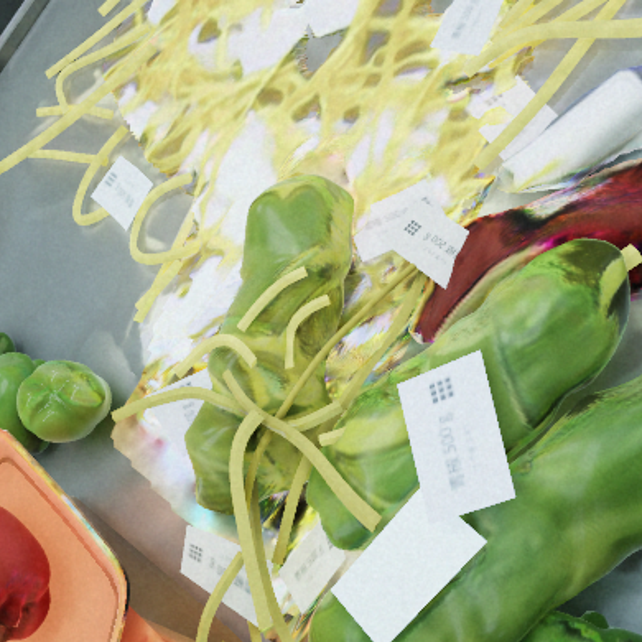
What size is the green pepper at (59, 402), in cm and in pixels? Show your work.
Real span: about 6.7 cm
Edges: (32, 431), (91, 371)
Span in the image = sqrt((91 - 32)^2 + (431 - 371)^2) = 84 px
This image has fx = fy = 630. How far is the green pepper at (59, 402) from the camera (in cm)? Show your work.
Depth = focal length * real span / span in the image = 630 * 6.7 / 84 = 50.2 cm
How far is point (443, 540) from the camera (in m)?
0.33
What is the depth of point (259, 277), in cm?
45.8
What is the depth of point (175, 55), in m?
0.69
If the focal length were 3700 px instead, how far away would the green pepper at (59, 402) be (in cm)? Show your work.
Depth = focal length * real span / span in the image = 3700 * 6.7 / 84 = 295.1 cm
